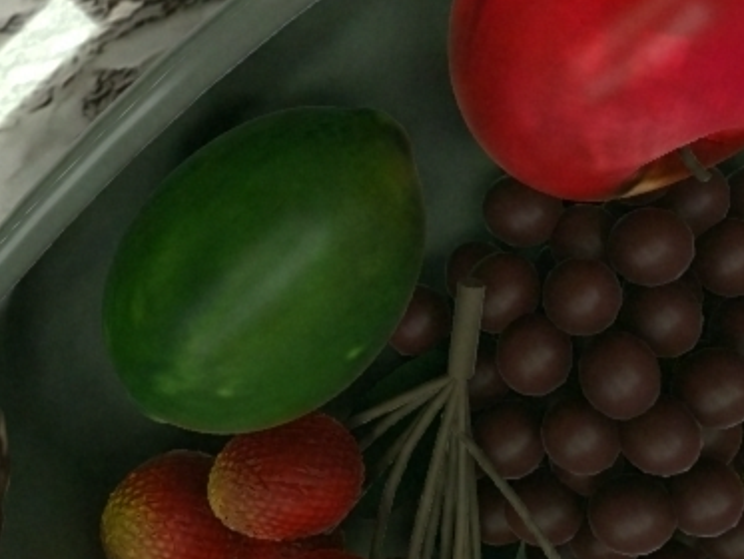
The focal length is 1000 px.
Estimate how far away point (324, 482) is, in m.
0.25
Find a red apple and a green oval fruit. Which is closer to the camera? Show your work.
Red apple: pixel (557, 68), depth ≈ 18.4 cm
Green oval fruit: pixel (280, 334), depth ≈ 20.6 cm
Comparison: 18.4 < 20.6
Closer: red apple
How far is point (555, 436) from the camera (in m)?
0.24
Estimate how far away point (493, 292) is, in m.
0.25
